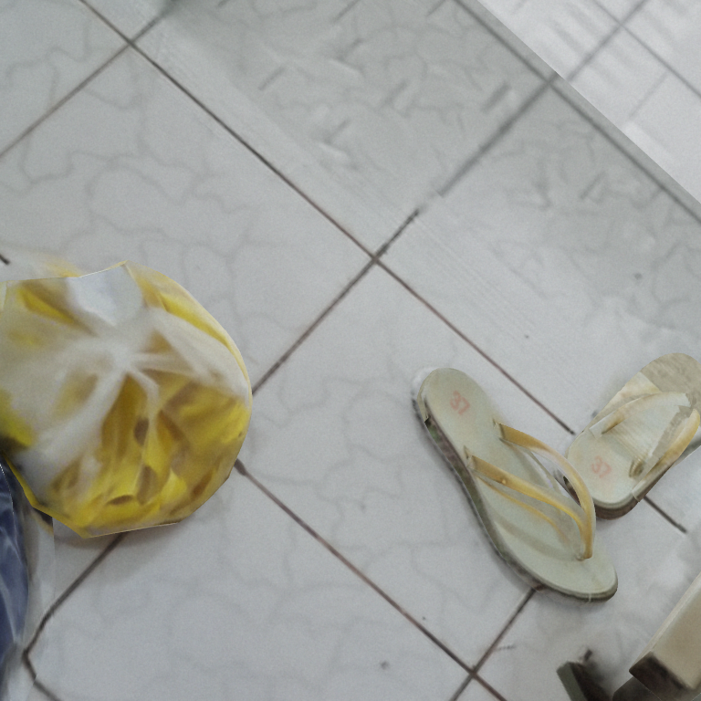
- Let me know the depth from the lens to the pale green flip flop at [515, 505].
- 2.60 m
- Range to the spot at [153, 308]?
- 2.37 m
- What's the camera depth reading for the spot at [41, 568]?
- 2.33 m
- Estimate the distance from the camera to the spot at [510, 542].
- 2.58 m
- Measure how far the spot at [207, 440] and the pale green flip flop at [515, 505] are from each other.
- 0.35 m
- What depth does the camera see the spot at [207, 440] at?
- 2.40 m
